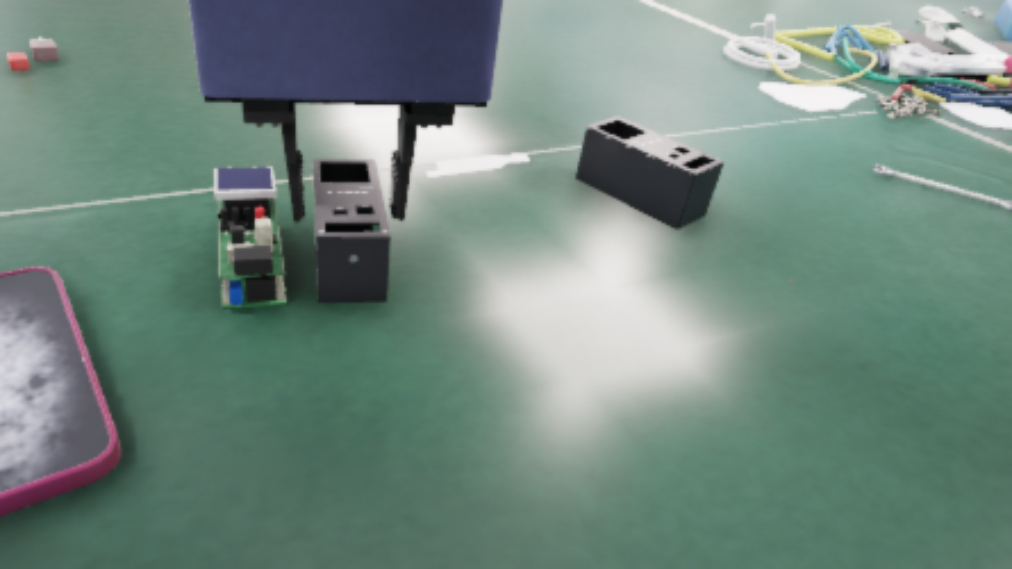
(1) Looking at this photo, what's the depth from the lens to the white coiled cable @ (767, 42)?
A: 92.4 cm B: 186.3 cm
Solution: A
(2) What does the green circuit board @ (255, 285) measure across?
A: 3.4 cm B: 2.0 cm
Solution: A
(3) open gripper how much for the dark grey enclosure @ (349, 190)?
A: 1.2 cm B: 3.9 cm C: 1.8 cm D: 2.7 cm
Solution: B
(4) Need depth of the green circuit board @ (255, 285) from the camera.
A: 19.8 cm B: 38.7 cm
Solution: B
